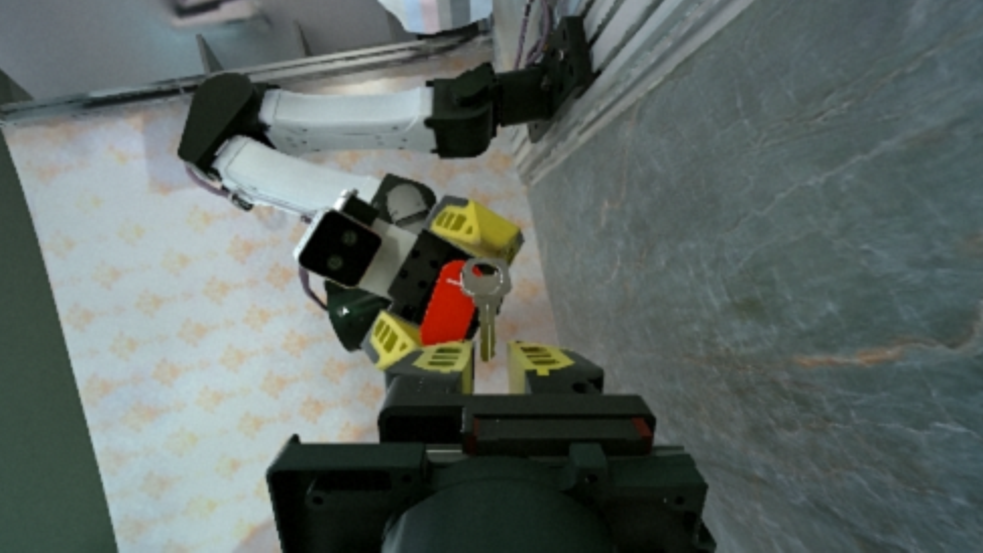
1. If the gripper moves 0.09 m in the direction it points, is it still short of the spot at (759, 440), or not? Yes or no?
No
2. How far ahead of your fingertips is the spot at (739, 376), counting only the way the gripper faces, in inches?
About 2.1 in.
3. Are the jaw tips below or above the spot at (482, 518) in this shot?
In the shot, the jaw tips are above the spot at (482, 518).
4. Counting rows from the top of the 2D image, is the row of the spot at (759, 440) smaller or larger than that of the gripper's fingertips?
The row number is larger for the spot at (759, 440).
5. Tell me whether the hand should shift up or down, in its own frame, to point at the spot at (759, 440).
The gripper should go down.
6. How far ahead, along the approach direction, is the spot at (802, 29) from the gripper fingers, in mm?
Something like 25 mm.
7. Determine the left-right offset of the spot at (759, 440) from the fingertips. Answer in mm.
Maybe 182 mm right.
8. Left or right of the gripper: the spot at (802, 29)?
Right, that's it.
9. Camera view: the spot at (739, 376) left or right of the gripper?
Going by the photo, right.
